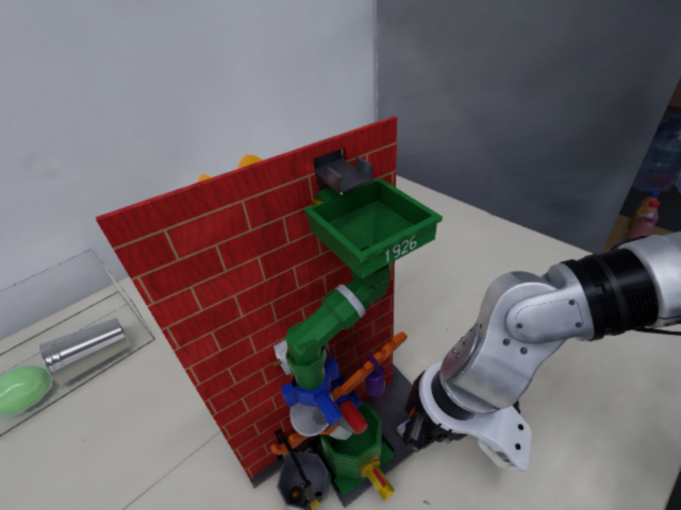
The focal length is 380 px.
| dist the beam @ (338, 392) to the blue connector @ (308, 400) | 1.9 inches |
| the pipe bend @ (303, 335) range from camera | 10.7 inches |
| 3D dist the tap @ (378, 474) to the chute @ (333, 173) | 12.4 inches |
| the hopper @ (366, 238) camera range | 11.2 inches |
